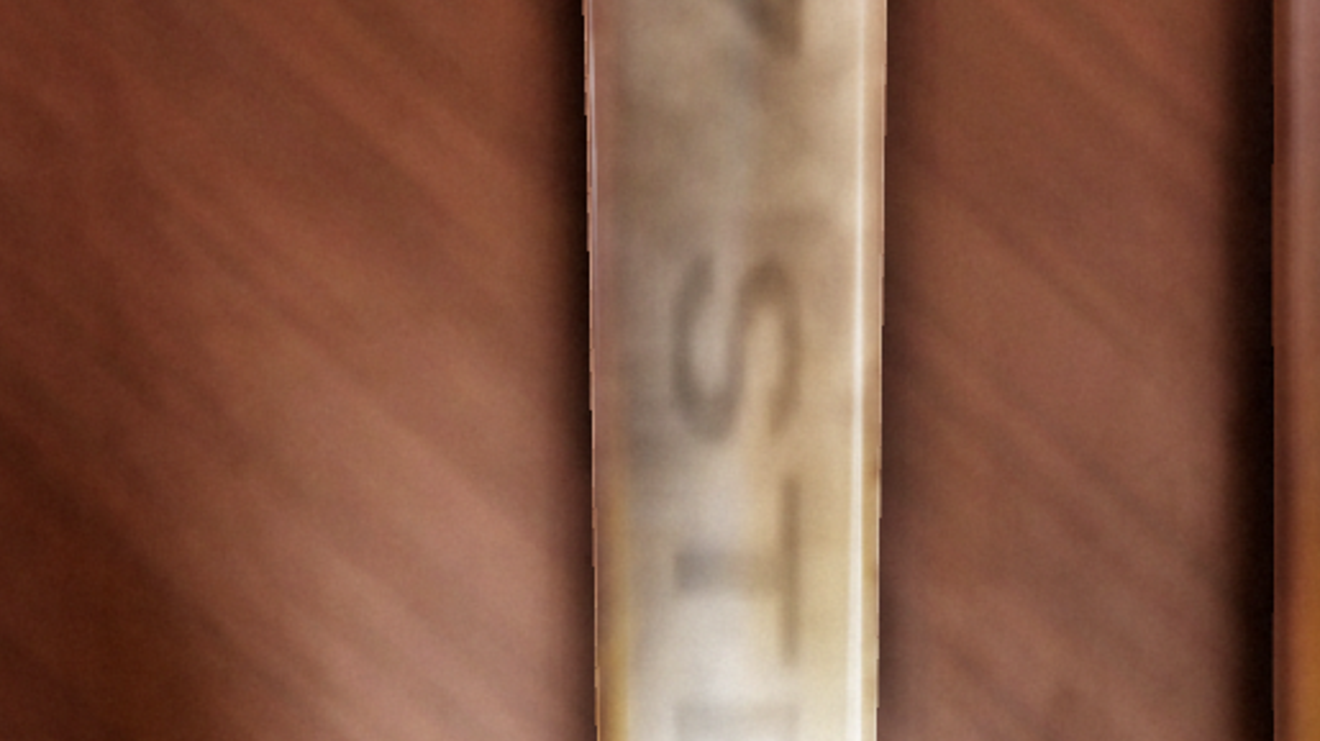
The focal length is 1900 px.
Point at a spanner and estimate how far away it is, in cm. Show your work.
Location: (739, 657)
Opposite edges: (592, 492), (878, 492)
Span in pixels = 878 - 592 = 286 px
Actual span ≈ 1.4 cm
Depth = focal length × actual span / span in pixels = 1900 × 1.4 / 286 = 9.3 cm
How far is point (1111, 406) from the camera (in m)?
0.095
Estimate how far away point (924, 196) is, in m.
0.093
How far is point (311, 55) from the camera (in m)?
0.093
